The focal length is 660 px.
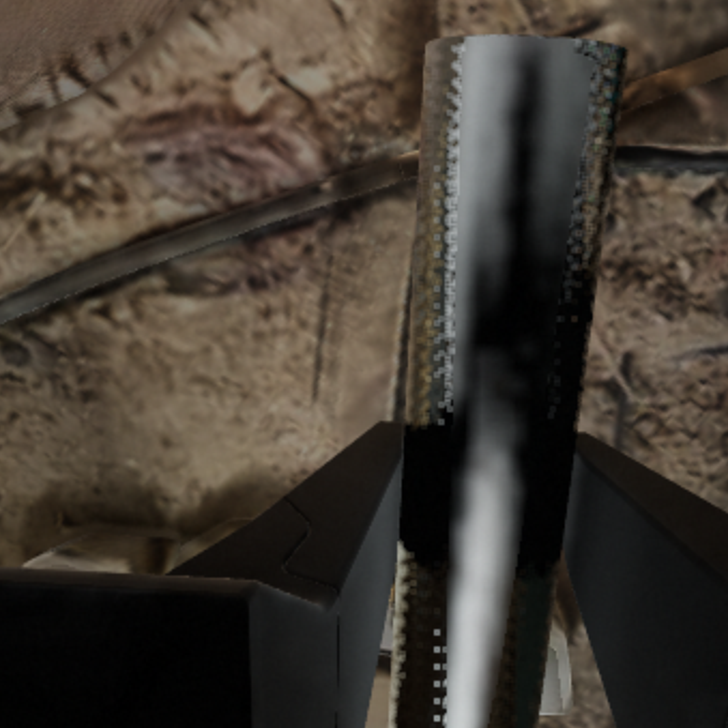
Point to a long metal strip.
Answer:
(527, 121)

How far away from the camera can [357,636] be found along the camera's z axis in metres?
0.068

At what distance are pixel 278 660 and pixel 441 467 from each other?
0.050 meters

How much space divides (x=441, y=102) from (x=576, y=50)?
1.6 centimetres

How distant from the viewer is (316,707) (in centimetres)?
5.2

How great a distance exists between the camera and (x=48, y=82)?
0.207 meters

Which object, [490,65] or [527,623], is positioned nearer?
[490,65]

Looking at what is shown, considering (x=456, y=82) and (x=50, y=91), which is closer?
(x=456, y=82)

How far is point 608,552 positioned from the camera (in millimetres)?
82

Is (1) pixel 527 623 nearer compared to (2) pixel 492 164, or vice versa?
(2) pixel 492 164

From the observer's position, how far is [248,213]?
219 millimetres

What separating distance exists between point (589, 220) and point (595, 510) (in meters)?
0.037

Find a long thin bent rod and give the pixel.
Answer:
(295, 205)

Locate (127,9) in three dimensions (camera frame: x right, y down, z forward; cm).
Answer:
(-7.0, -10.6, 19.7)

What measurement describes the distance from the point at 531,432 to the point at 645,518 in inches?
0.66

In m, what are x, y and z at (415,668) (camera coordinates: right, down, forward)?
(0.008, 0.045, 0.100)

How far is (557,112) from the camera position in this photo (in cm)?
7.0

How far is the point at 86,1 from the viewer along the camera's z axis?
18.6 cm

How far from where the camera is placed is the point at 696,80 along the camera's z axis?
0.680 feet
